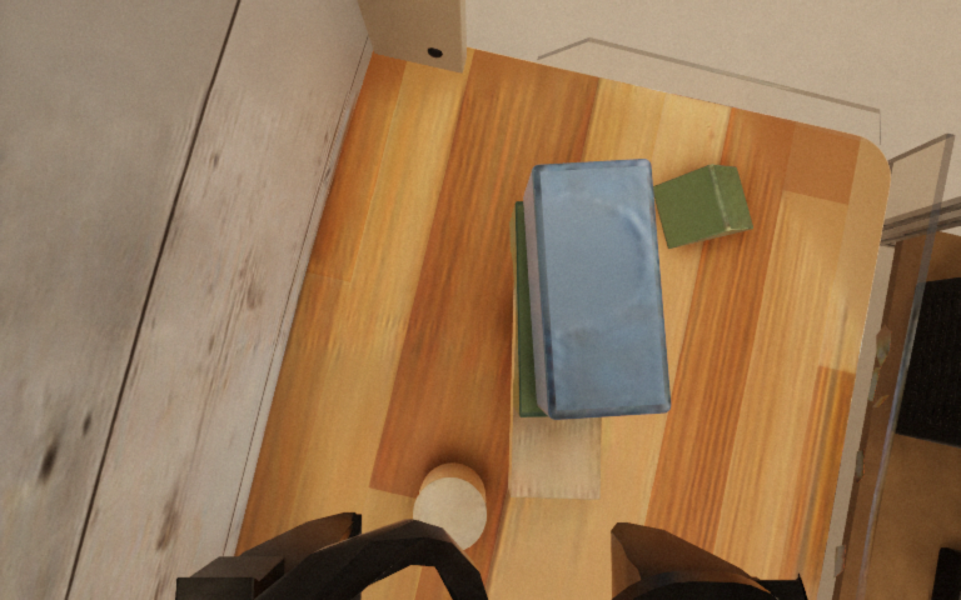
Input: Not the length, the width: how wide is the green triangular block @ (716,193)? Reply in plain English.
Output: For the green triangular block @ (716,193), the width is 0.039 m.
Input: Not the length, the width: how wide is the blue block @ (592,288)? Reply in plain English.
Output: For the blue block @ (592,288), the width is 0.033 m.
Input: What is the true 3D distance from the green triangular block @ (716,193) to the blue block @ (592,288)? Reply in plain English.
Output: The estimated distance from the blue block @ (592,288) to the green triangular block @ (716,193) is 0.144 m.
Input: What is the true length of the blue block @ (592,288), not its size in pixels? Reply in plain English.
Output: Judging from the image, the blue block @ (592,288) is about 0.059 m long.
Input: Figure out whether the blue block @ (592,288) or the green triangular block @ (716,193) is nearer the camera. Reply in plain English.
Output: For the green triangular block @ (716,193) versus the blue block @ (592,288), closer to the camera is the blue block.
